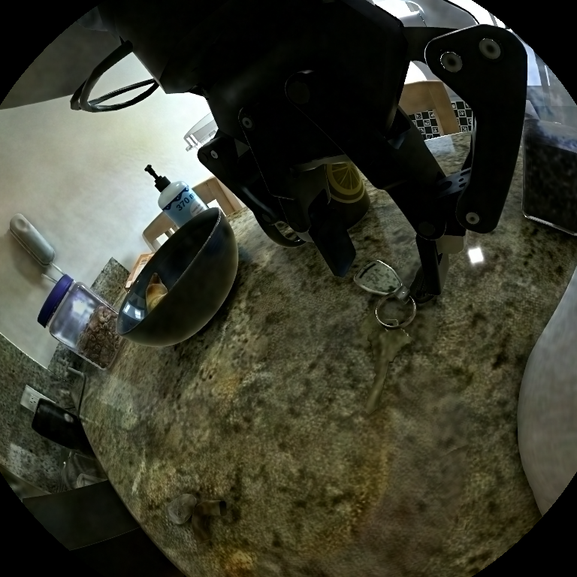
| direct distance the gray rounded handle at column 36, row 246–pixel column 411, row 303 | 88.4 centimetres. |
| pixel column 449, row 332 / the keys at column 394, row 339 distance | 3.2 centimetres. |
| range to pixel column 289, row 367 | 15.0 centimetres. |
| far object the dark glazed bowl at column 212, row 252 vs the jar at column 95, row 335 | The jar. |
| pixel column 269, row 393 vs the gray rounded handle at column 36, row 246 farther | The gray rounded handle at column 36, row 246. |
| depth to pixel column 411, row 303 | 13.0 centimetres. |
